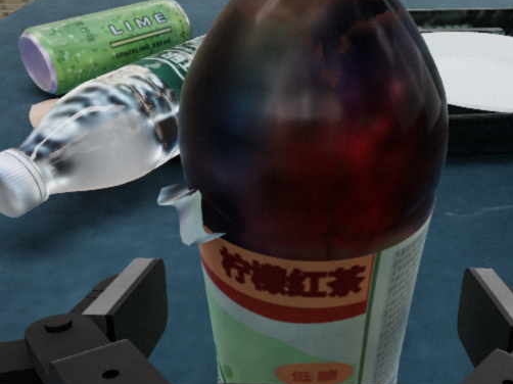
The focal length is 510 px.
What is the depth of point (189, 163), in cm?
11.3
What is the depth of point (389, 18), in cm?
10.2
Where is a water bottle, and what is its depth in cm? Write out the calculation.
Position in the image: (115, 144)
Edges: (99, 76), (140, 176)
Span in pixels = √((140 - 99)² + (176 - 76)²) = 108 px
Actual span ≈ 6.3 cm
Distance from the camera = focal length × actual span / span in pixels = 510 × 6.3 / 108 = 29.8 cm
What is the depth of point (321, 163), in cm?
9.9
